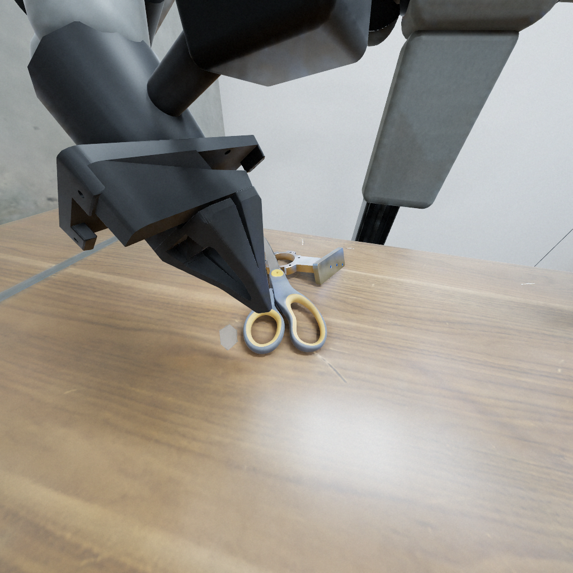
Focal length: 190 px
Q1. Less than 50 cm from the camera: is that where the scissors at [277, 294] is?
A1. yes

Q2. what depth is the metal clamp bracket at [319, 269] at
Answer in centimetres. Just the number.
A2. 25.7

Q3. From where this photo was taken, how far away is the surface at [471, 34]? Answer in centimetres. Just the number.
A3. 31.3

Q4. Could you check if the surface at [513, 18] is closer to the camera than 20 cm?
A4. no

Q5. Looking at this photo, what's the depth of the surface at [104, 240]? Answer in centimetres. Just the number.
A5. 33.1

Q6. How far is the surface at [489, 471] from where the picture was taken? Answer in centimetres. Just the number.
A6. 12.9

